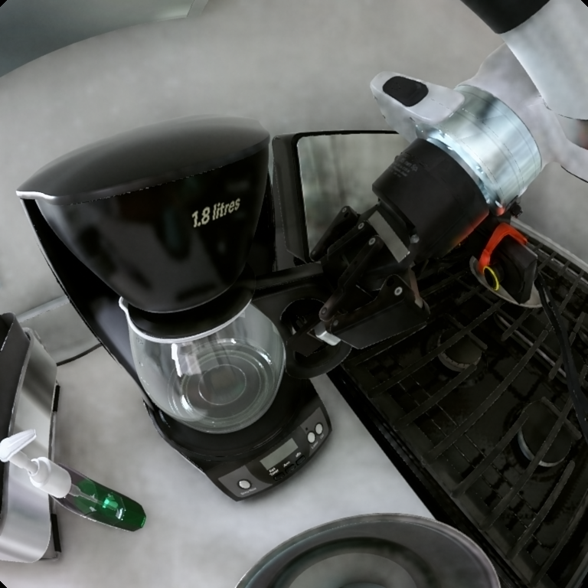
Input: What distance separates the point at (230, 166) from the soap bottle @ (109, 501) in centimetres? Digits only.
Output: 27.8
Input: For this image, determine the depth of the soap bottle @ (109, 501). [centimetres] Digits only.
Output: 16.3
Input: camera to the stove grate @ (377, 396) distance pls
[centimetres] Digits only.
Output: 30.4
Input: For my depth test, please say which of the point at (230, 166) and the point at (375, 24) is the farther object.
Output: point at (375, 24)
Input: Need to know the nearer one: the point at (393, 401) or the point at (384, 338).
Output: point at (384, 338)
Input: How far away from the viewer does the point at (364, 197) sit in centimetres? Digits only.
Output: 36.7
